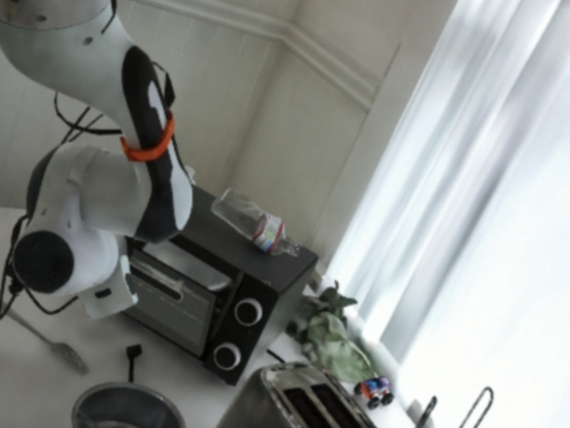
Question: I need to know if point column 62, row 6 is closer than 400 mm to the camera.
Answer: Nope

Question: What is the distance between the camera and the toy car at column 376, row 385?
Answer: Approximately 1275 mm

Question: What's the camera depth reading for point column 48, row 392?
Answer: Approximately 1019 mm

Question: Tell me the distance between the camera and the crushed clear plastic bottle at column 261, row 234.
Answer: Approximately 1198 mm

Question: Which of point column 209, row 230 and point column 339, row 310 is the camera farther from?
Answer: Point column 339, row 310

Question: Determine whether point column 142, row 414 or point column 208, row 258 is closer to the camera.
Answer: Point column 142, row 414

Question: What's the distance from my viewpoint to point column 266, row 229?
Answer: Approximately 1207 mm

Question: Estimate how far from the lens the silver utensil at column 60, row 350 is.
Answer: Approximately 1087 mm

